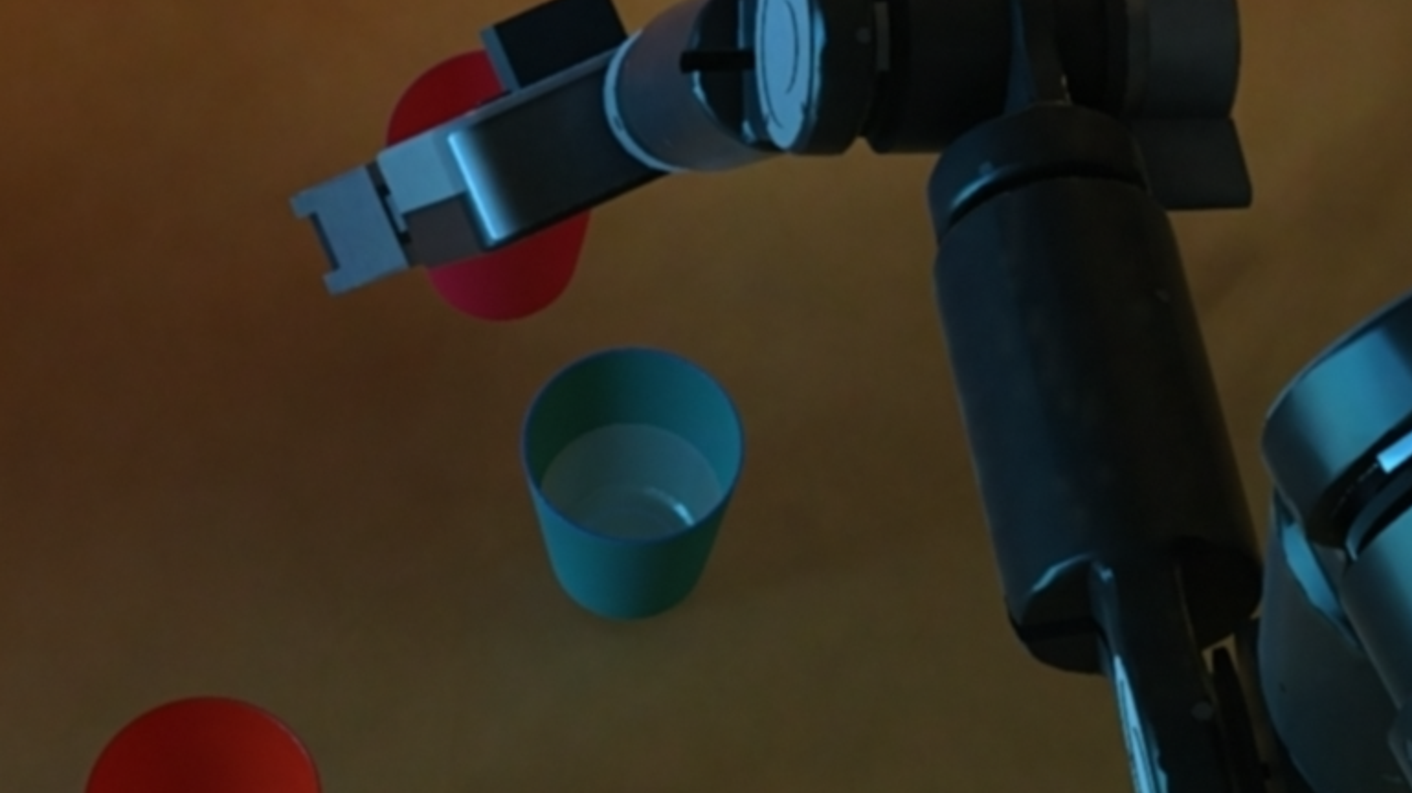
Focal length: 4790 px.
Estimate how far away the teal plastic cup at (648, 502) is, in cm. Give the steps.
Physical span ~ 9.8 cm
Edges: (606, 350), (677, 605)
Apparent span = sqrt((677 - 606)**2 + (605 - 350)**2) = 265 px
Distance = focal length * physical span / apparent span = 4790 * 9.8 / 265 = 177.1 cm
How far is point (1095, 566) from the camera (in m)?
1.182
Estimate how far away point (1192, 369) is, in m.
1.222
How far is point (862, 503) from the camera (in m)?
1.762
